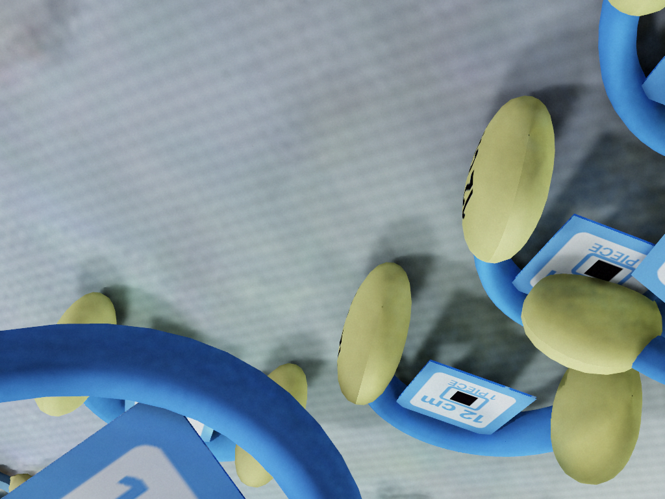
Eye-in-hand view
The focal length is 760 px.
| further back: the surface at <587, 485> or the surface at <491, 235> | The surface at <587, 485>. |
| the surface at <551, 127> observed depth | 21.5cm. |
| distance from camera to the surface at <320, 284> | 30.0cm. |
